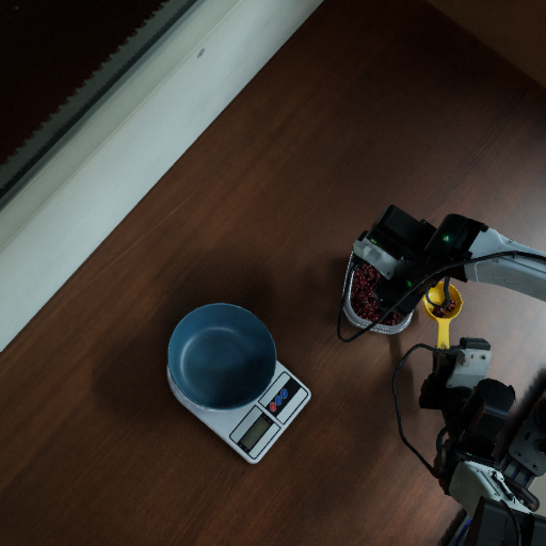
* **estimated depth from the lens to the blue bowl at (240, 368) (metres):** 1.53
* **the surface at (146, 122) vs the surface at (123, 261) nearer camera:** surface at (146, 122)
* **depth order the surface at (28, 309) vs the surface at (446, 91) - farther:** surface at (446, 91)
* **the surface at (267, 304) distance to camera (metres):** 1.62
